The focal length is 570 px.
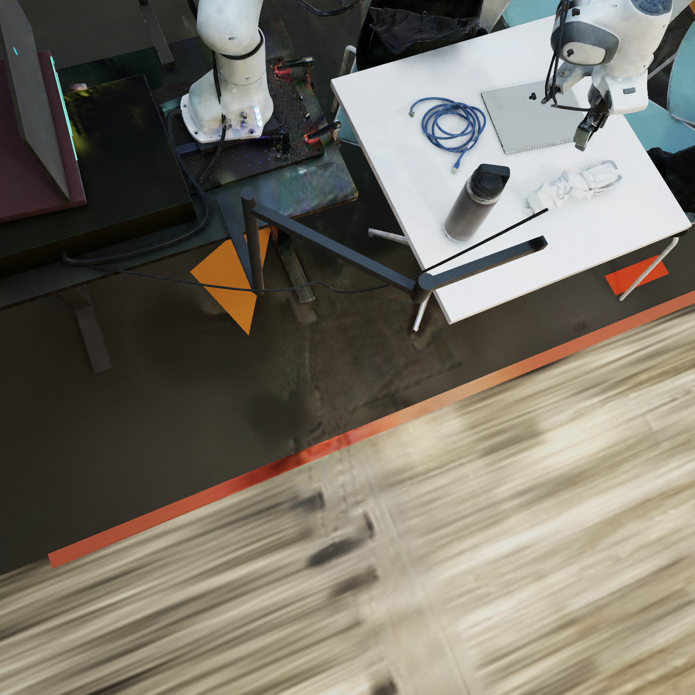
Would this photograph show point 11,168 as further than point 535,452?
No

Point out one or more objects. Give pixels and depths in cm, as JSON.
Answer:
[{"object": "blue coiled cable", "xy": [456, 104], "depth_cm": 153.7}, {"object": "dark purple water bottle", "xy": [455, 223], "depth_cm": 138.7}]

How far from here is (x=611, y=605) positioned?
195.0 centimetres

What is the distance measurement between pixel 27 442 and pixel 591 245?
185.5cm

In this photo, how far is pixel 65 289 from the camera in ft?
4.251

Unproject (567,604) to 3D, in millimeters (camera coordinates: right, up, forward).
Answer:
(753, -877, 1936)

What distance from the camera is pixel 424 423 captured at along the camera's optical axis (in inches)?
80.93

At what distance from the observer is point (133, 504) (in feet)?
6.152

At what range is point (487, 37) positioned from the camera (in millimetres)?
1658

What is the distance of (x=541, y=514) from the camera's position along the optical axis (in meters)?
2.010

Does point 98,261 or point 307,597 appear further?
point 307,597

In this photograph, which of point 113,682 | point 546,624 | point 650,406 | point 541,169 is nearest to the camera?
point 541,169

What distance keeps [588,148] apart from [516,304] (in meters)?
0.748

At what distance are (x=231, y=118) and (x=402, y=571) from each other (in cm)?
148.8

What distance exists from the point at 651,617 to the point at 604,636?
0.618ft

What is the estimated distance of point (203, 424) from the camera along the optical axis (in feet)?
6.464

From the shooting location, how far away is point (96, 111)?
131.3cm

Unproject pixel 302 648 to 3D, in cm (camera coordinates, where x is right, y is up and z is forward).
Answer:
(-14.5, -96.3, 181.1)
